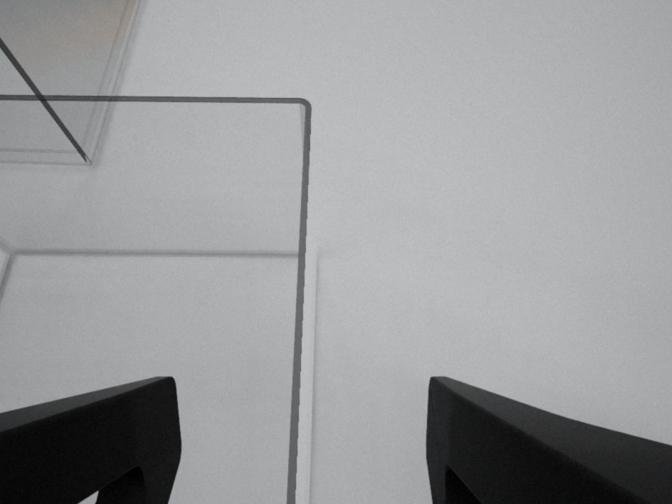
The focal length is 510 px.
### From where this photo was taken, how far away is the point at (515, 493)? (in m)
0.042 metres.

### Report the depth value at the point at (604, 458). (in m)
0.033 metres.

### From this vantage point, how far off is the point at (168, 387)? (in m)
0.076 metres.

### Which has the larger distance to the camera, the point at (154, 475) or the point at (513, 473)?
The point at (154, 475).

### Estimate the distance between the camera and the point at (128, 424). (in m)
0.062 metres.

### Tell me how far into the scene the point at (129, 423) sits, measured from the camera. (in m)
0.063 metres.

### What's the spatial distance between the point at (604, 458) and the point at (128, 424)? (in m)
0.052 metres.

